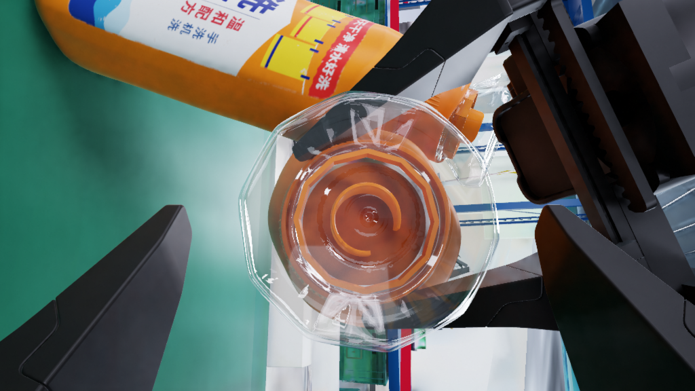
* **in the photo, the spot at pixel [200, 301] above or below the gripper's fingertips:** below
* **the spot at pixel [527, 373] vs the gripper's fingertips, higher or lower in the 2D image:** lower
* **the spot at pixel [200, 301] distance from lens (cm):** 49.2
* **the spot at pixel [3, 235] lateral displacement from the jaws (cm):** 20.0 left
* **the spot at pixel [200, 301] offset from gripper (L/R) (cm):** 15.6 left
